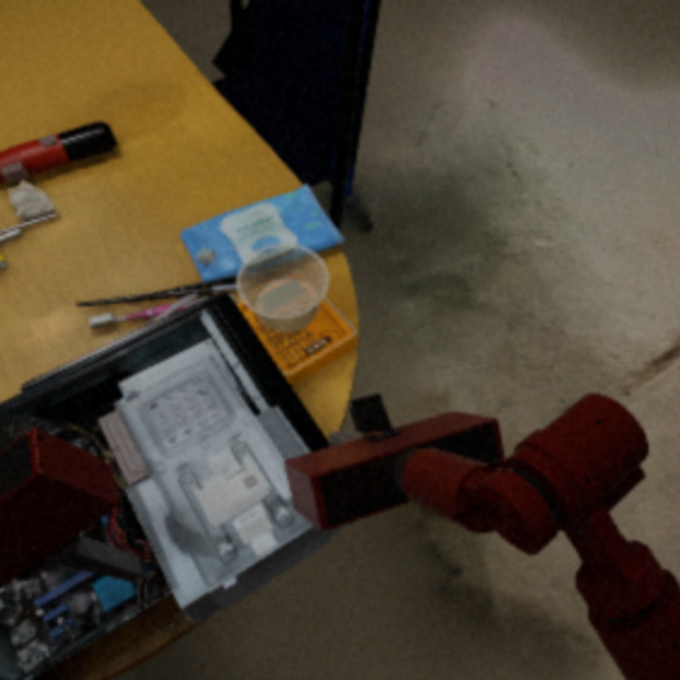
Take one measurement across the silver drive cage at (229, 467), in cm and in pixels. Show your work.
Physical span: about 17.1 cm
Edges: (139, 523), (294, 427)
Span in pixels = sqrt((294 - 139)^2 + (523 - 427)^2) = 182 px
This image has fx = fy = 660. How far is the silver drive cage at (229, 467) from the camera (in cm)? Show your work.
Distance = focal length * physical span / span in pixels = 660 * 17.1 / 182 = 62.0 cm
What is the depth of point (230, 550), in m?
0.59
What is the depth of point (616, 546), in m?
0.39
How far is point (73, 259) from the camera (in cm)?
90.5
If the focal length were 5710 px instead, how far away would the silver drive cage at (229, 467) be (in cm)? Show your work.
Distance = focal length * physical span / span in pixels = 5710 * 17.1 / 182 = 536.5 cm
